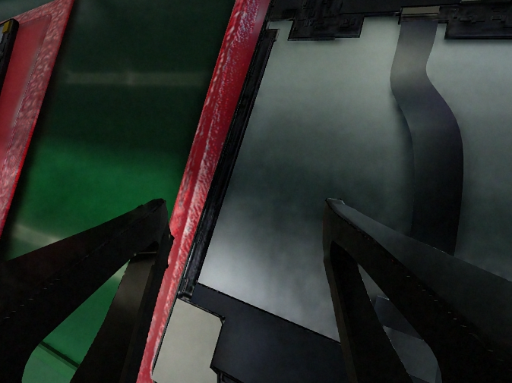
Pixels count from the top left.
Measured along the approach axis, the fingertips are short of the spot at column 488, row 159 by 2.2 cm.
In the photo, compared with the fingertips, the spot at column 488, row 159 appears higher.
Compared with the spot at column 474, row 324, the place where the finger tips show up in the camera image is higher.
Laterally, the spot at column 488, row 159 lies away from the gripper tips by 9.0 cm to the right.
